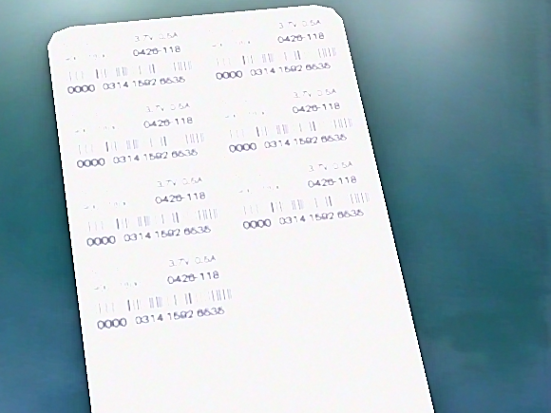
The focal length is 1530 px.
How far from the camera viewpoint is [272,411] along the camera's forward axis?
0.434 meters

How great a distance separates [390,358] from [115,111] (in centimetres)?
11.5

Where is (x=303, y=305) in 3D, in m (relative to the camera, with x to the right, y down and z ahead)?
(0.008, 0.029, 0.451)

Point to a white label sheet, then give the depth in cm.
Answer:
(319,369), 44.1 cm

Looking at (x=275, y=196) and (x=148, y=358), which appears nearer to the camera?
(x=148, y=358)

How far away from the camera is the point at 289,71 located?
490 mm

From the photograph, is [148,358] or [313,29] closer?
[148,358]

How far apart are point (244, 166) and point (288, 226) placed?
0.024 m

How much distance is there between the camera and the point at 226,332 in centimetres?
44.4

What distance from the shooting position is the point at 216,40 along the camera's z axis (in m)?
0.493

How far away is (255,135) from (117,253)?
0.059 metres

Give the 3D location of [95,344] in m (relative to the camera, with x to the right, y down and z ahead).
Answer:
(-0.052, 0.039, 0.439)

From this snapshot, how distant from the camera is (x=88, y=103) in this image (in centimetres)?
47.7

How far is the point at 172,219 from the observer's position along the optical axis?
18.11 inches

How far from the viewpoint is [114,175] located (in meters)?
0.466

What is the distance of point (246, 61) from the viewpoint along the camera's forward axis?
1.607ft

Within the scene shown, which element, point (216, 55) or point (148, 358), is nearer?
point (148, 358)

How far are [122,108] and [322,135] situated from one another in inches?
2.48
